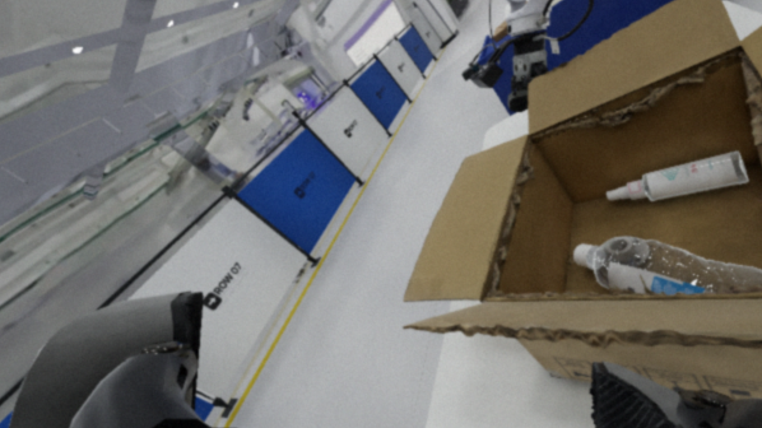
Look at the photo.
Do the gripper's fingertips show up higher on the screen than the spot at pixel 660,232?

No.

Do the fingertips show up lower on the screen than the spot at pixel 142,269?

Yes.

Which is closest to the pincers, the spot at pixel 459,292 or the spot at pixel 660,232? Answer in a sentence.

When the spot at pixel 459,292 and the spot at pixel 660,232 are compared by distance to the fingertips, the closer is the spot at pixel 459,292.

